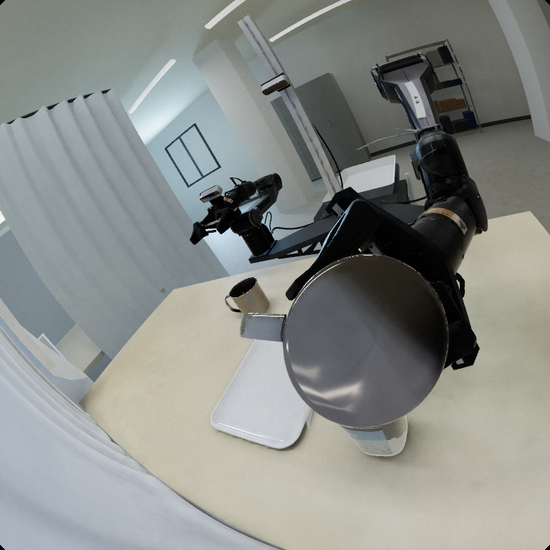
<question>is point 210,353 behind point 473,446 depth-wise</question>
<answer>yes</answer>
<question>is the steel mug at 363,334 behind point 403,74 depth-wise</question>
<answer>no</answer>
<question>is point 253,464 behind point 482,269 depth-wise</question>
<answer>no</answer>
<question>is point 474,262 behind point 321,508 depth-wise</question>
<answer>yes</answer>
